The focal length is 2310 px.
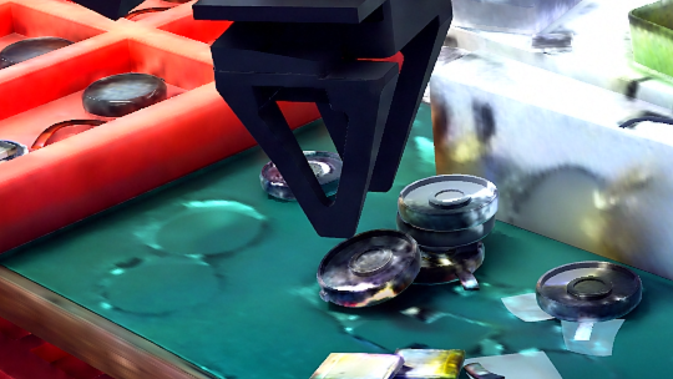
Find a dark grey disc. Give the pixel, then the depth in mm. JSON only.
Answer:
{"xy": [606, 281], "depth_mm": 975}

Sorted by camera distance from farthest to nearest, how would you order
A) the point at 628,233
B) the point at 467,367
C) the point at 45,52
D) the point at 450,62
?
the point at 45,52 → the point at 450,62 → the point at 628,233 → the point at 467,367

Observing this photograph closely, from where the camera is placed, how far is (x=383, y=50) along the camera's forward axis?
84.2 centimetres

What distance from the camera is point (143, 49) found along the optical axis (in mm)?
1227

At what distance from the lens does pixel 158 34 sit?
48.63 inches

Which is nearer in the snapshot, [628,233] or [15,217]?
[628,233]

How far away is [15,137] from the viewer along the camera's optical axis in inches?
46.04

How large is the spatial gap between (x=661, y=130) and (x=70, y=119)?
347 millimetres

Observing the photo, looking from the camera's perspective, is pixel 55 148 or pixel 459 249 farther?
pixel 55 148

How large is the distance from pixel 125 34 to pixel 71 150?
0.161 m

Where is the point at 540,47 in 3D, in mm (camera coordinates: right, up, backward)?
(92, 64, -1043)

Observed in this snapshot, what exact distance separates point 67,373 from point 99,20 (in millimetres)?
193

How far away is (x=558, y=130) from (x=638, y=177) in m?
0.046

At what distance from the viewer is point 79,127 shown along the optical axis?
3.853ft

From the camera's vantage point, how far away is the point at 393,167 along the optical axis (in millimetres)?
914

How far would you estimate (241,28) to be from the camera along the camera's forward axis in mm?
853

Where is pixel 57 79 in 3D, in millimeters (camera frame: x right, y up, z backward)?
(-146, 58, -1211)

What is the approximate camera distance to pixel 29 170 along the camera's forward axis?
3.526 ft

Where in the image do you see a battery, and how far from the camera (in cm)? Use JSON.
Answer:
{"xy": [353, 372], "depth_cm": 92.4}
